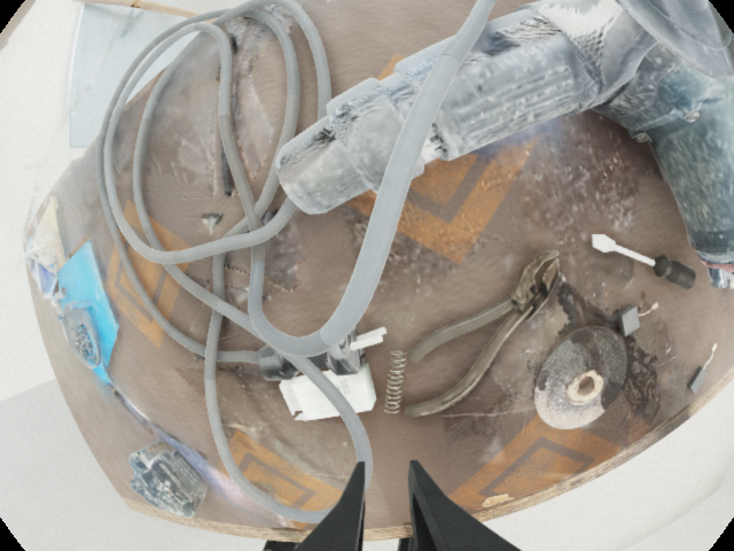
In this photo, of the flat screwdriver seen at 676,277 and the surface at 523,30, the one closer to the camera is the surface at 523,30.
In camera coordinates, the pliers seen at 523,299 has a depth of 17 cm.
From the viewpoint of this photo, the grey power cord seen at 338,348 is 17 cm away.
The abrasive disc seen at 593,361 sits 17 cm from the camera.
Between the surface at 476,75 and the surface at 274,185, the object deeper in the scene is the surface at 274,185.
